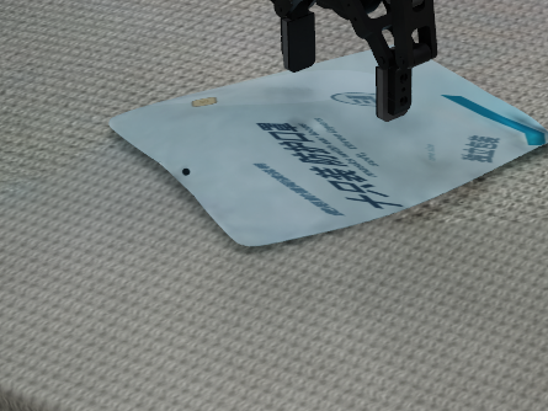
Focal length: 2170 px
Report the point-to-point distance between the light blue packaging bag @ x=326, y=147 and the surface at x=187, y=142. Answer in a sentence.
In the real scene, the light blue packaging bag @ x=326, y=147 and the surface at x=187, y=142 are separated by 0.3ft, point to point.
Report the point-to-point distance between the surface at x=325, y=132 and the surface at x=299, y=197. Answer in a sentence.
In the real scene, the surface at x=325, y=132 and the surface at x=299, y=197 are separated by 0.2ft, point to point.
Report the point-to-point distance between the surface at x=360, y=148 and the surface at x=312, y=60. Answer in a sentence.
In the real scene, the surface at x=360, y=148 and the surface at x=312, y=60 are separated by 0.3ft, point to point.
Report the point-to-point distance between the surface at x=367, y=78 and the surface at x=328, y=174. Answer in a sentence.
In the real scene, the surface at x=367, y=78 and the surface at x=328, y=174 are separated by 0.4ft, point to point.
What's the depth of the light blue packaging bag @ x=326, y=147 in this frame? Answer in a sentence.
Seen from the camera, the light blue packaging bag @ x=326, y=147 lies at a depth of 4.5ft.
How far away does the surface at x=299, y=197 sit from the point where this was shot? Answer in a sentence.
The surface at x=299, y=197 is at a depth of 4.4ft.
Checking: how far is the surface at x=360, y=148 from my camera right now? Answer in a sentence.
The distance between the lens and the surface at x=360, y=148 is 4.5ft.
